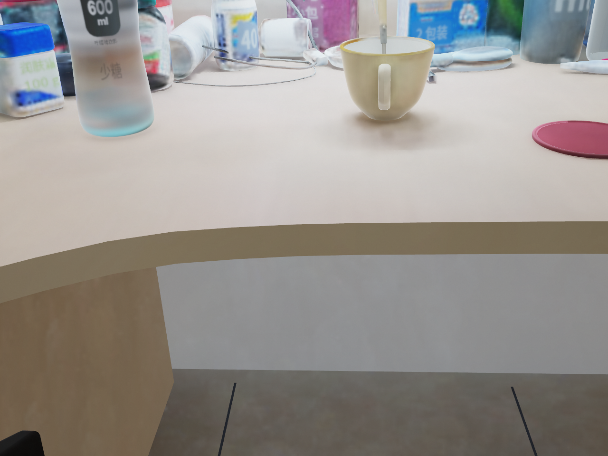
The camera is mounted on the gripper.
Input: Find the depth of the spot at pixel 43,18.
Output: 30.3 in.
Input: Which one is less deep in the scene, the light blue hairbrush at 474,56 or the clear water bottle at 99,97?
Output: The clear water bottle.
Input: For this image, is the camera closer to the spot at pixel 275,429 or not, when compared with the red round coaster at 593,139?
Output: No.
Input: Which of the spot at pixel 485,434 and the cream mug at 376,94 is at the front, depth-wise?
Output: The cream mug at 376,94.
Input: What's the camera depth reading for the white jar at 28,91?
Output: 26.3 in.
